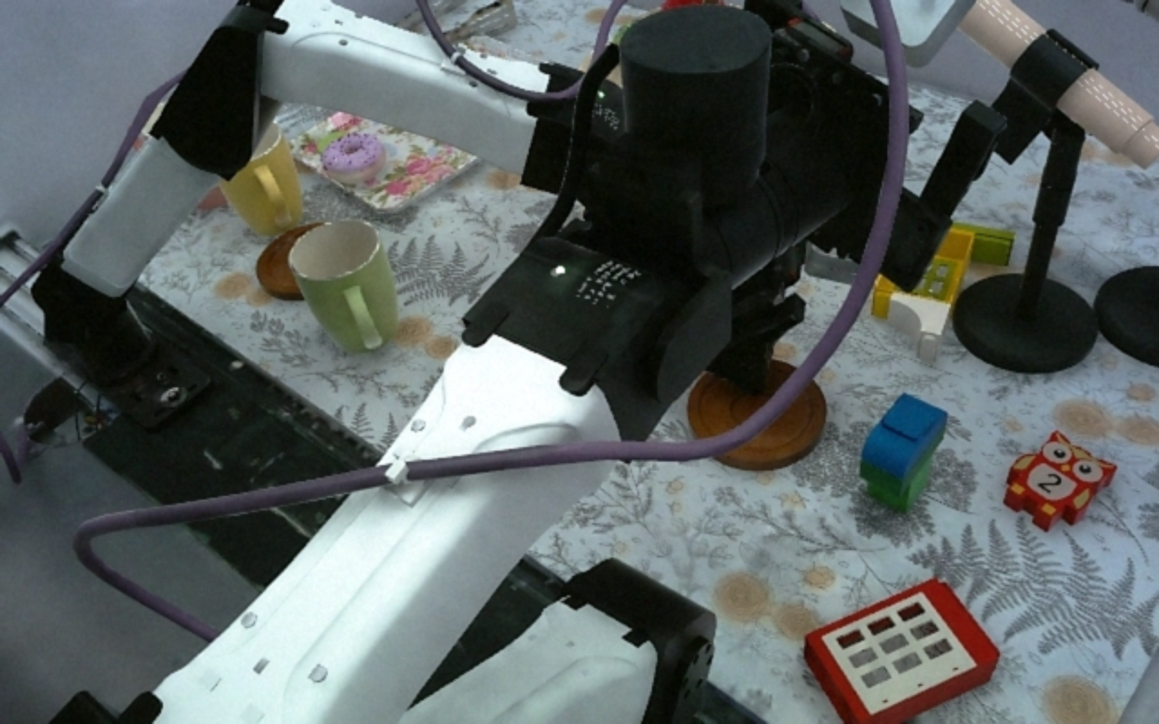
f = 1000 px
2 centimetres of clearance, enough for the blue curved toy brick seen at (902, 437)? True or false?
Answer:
false
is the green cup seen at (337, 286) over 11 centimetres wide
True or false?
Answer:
false
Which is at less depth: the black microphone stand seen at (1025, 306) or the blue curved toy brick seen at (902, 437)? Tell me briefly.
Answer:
The blue curved toy brick.
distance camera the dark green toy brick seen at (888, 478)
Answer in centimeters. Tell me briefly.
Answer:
Estimated at 68.9 centimetres.
